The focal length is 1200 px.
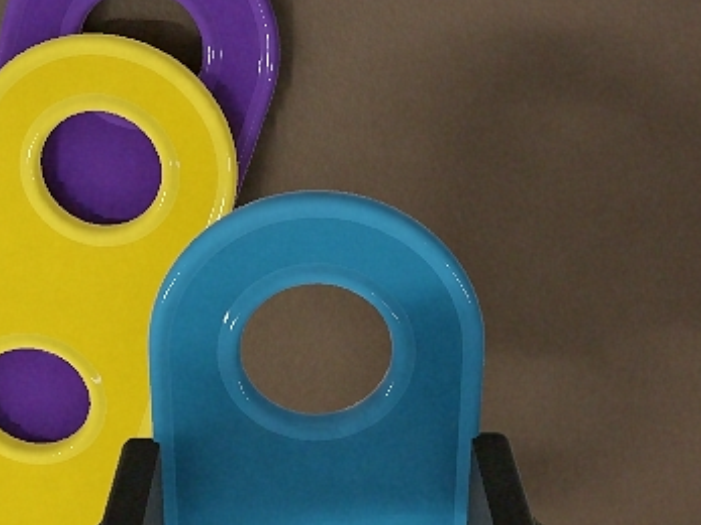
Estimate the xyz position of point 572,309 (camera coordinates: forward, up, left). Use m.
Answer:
(0.246, -0.010, -0.045)

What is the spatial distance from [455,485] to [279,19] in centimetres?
9.2

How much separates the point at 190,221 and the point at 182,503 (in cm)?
5.9

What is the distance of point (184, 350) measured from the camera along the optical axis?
18.3 cm

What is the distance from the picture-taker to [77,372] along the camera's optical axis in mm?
247

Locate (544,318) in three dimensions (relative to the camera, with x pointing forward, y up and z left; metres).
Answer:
(0.247, -0.011, -0.040)

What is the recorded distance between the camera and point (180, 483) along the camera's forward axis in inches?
7.56

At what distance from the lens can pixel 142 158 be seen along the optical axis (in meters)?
0.229

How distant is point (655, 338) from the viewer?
0.249 metres

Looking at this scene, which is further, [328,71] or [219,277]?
[328,71]

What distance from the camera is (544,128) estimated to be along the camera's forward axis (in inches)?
9.13

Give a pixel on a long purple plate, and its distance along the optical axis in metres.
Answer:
(245,7), 0.218 metres

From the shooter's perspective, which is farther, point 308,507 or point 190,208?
point 190,208

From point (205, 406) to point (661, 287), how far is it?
0.344ft

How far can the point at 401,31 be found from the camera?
22.5cm

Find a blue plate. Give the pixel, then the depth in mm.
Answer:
(336,511), 195 mm

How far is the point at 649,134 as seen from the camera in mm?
232

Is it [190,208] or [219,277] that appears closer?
[219,277]

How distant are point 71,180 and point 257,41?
0.046 meters
